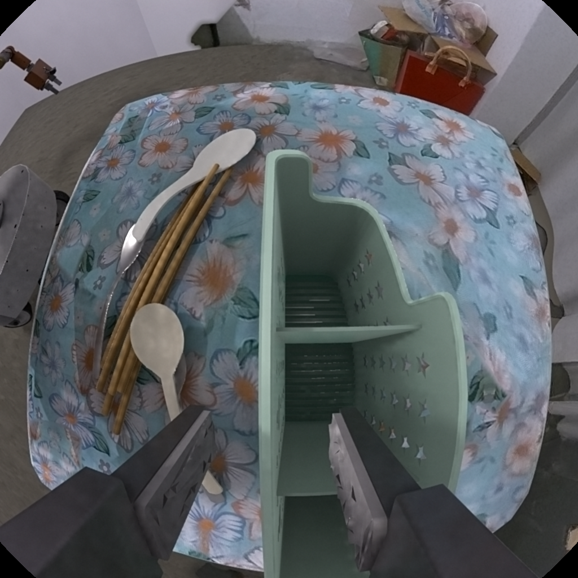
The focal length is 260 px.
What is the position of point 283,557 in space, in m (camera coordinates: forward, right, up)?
(0.091, -0.003, -0.147)

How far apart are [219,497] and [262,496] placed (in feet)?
0.591

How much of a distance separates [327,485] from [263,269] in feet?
0.287

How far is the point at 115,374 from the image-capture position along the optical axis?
196mm

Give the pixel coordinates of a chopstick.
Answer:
(202, 189)

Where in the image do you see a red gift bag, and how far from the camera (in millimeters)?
(448,85), 767 millimeters

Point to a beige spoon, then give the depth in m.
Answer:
(154, 322), 0.203 m

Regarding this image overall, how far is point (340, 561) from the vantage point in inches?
3.38

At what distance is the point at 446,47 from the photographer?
58.1cm

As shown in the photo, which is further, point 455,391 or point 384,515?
point 455,391

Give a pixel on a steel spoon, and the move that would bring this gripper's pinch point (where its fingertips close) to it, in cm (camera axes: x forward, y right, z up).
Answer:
[134, 247], offset (17.7, -15.6, 8.2)

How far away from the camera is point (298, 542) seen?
0.106 meters

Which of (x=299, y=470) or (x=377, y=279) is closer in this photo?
(x=299, y=470)

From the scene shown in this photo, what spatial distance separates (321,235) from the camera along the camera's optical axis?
0.152m

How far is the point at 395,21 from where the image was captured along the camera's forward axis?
664mm

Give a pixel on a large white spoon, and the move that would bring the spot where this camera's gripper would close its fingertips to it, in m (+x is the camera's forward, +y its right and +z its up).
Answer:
(227, 153), offset (0.194, -0.062, 0.186)

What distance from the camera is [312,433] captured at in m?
0.159

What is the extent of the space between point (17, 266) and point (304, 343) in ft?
2.602

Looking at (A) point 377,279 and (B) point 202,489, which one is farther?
(B) point 202,489

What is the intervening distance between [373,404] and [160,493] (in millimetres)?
147

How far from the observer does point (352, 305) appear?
191mm

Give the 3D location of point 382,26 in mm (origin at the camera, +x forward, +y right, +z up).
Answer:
(716, 422, 1186)
